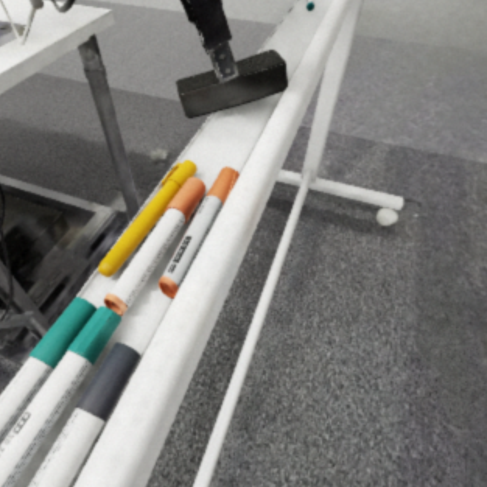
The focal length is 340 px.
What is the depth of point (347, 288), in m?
1.151
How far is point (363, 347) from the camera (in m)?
1.021
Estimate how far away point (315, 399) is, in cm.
93.1
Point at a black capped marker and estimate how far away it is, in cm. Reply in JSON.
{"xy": [81, 422], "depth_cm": 18.0}
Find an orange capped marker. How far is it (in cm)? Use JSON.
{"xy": [129, 288], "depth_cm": 23.3}
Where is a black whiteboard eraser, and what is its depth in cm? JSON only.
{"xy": [259, 80], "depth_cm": 37.3}
